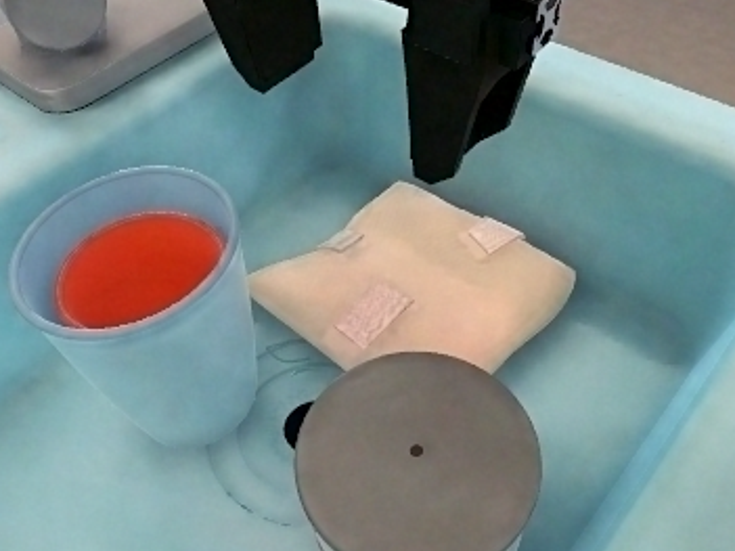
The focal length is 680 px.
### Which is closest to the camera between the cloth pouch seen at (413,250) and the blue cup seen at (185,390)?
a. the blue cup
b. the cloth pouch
a. the blue cup

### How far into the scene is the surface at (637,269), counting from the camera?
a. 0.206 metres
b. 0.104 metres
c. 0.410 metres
a. 0.206 metres

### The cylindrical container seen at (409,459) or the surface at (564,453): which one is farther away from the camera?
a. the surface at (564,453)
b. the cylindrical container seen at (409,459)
a. the surface at (564,453)

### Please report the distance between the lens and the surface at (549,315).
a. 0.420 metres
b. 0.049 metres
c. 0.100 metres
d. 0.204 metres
d. 0.204 metres

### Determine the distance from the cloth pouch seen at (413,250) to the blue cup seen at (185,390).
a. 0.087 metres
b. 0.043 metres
a. 0.087 metres

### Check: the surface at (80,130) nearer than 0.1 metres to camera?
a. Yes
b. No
b. No

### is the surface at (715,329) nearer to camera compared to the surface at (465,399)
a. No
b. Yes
a. No

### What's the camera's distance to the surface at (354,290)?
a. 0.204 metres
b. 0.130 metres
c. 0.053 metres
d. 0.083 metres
a. 0.204 metres

